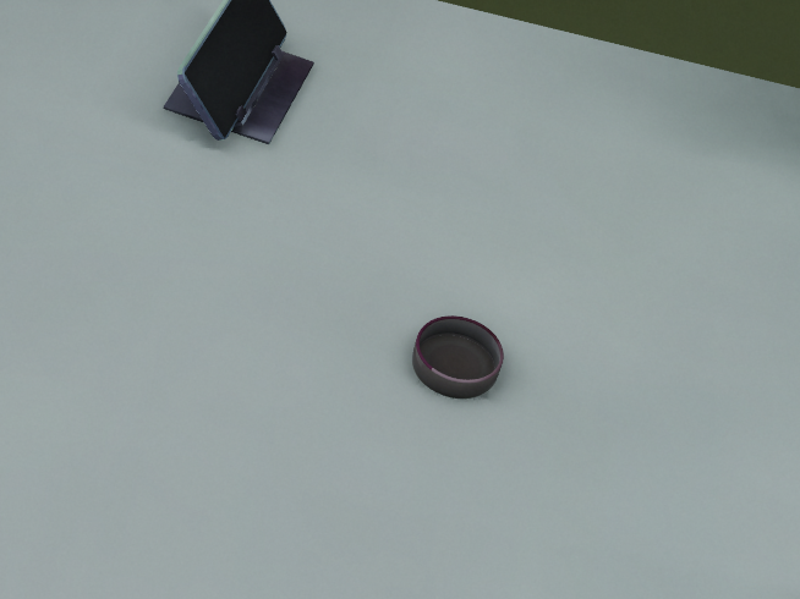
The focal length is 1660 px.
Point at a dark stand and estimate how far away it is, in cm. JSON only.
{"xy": [277, 92], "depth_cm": 144.8}
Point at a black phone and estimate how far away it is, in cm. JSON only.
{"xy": [231, 31], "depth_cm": 140.7}
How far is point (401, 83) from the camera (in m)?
1.501
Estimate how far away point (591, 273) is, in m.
1.385
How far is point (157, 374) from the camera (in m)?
1.208
